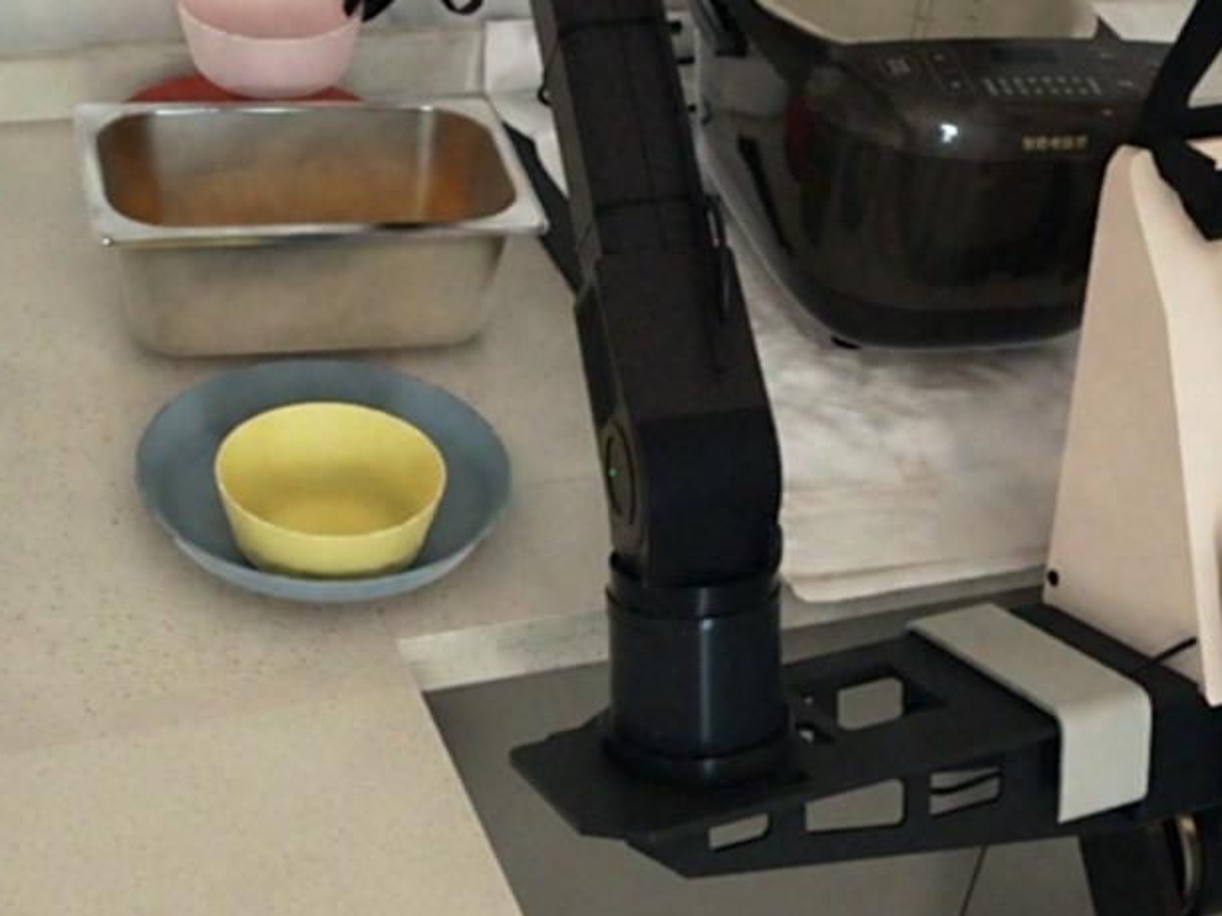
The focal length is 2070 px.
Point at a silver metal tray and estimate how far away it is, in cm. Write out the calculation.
Position in the image: (354, 237)
Edges: (91, 230), (548, 224)
Span in the image = √((548 − 91)² + (230 − 224)²) = 457 px
True span ≈ 25.7 cm
Distance = focal length × true span ÷ span in the image = 2070 × 25.7 ÷ 457 = 116.4 cm
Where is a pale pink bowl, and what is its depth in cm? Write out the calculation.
Position in the image: (269, 44)
Edges: (185, 28), (357, 28)
Span in the image = 357 − 185 = 172 px
True span ≈ 10.6 cm
Distance = focal length × true span ÷ span in the image = 2070 × 10.6 ÷ 172 = 127.6 cm
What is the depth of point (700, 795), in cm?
91.6
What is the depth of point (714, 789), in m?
0.921
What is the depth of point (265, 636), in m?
1.050
